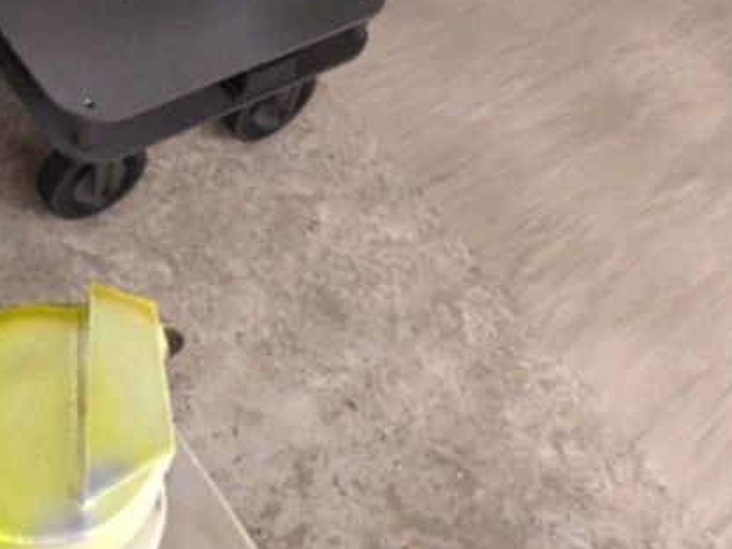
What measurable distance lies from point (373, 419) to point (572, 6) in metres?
1.146

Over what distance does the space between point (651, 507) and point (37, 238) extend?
107.3 cm

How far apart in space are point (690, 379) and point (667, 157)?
50.5 centimetres

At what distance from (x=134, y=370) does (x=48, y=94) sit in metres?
0.939

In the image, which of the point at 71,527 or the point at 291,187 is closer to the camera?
the point at 71,527

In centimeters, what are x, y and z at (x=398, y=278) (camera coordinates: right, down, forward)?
(5.3, 0.9, 152.0)

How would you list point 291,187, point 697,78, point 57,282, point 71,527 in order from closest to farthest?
point 71,527 → point 57,282 → point 291,187 → point 697,78

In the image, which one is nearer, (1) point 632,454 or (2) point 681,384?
(1) point 632,454

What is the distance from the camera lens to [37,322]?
20.2 centimetres

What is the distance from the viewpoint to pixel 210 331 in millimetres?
1349

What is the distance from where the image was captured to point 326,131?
1637mm

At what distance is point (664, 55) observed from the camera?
2.062m

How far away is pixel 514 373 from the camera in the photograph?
150.0 centimetres

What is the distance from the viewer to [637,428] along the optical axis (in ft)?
5.008

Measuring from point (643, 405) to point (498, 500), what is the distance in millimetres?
346

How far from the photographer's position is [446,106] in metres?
1.768

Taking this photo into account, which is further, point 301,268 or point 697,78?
point 697,78

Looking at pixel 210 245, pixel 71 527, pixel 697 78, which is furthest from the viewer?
pixel 697 78

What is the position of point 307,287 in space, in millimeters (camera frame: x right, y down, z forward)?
(-99, 23, 1450)

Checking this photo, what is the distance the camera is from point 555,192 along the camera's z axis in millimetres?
1744

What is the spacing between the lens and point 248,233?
146.7 centimetres

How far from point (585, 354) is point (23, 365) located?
1.453 m

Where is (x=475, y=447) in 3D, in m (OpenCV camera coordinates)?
(0.172, 0.276, 1.403)
